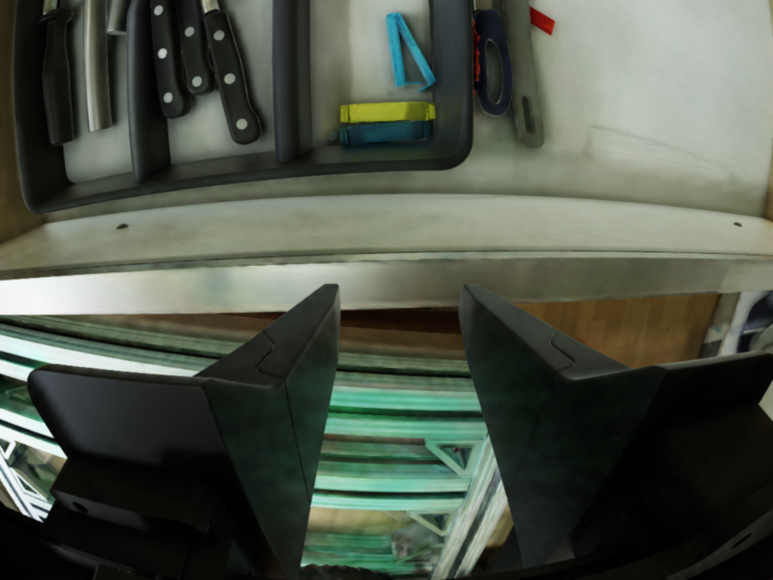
The utensils located at (244, 134) lies ahead of the gripper tips, along the gripper axis, by 6.7 in.
In the wrist camera image, pointing straight at the black handled utensil located at (55, 63) requires the gripper to move up.
The three-part move needed to put the fingertips on the dark blue clip located at (401, 134) is 0.5 in right, 1.0 in up and 7.0 in forward.
Lining the jaws up with the point at (589, 146) requires a translation of 6.7 in right and 0.9 in up.
